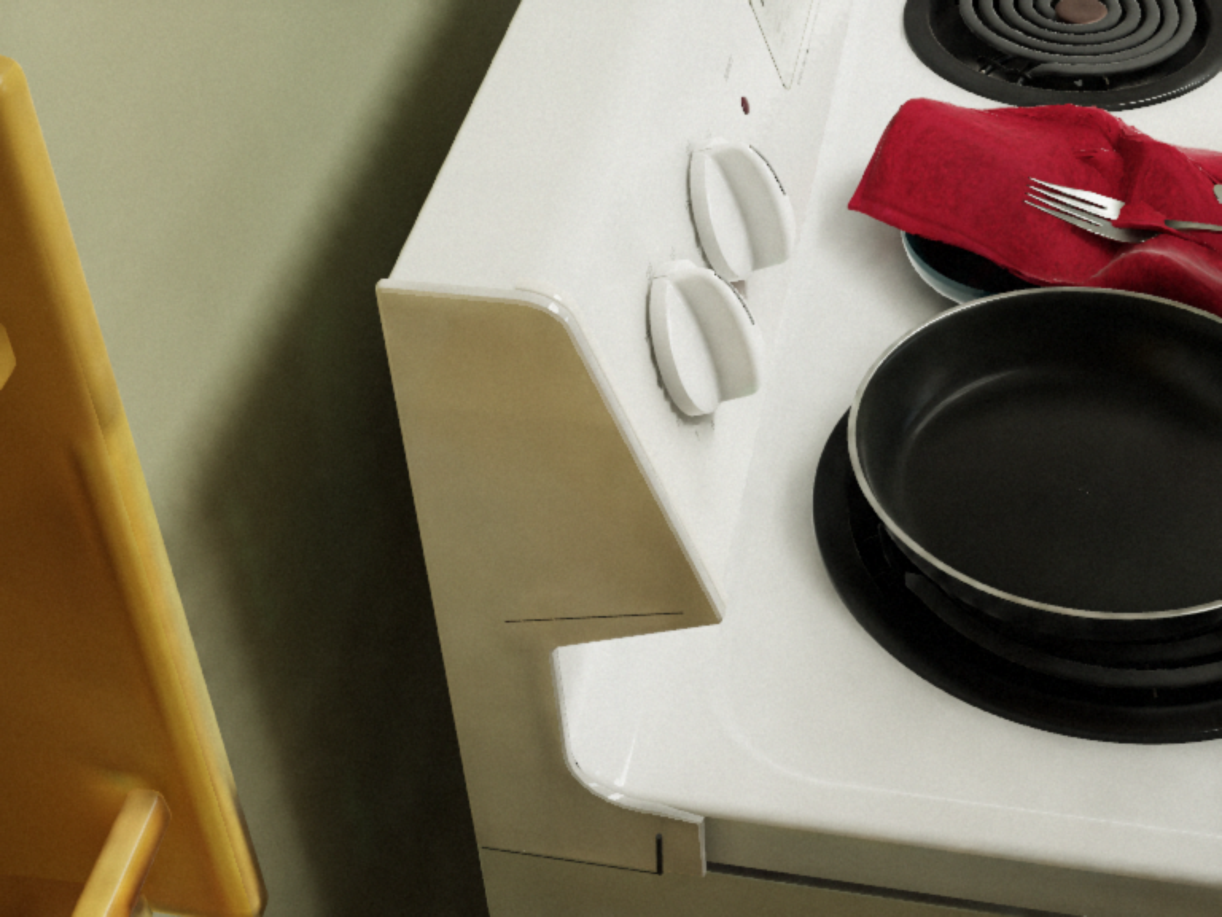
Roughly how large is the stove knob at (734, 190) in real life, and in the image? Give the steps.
Actual size ≈ 5.0 cm
Edges: (717, 137), (761, 269)
Size in pixels = √((761 - 717)² + (269 - 137)²) = 139 px
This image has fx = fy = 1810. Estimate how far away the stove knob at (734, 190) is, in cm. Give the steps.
Depth = focal length × actual size / size in pixels = 1810 × 5.0 / 139 = 65.1 cm
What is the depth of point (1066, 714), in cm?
70.5
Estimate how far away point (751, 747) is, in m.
0.706
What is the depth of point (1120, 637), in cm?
70.7
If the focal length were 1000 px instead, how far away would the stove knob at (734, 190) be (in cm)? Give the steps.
Depth = focal length × actual size / size in pixels = 1000 × 5.0 / 139 = 36.0 cm
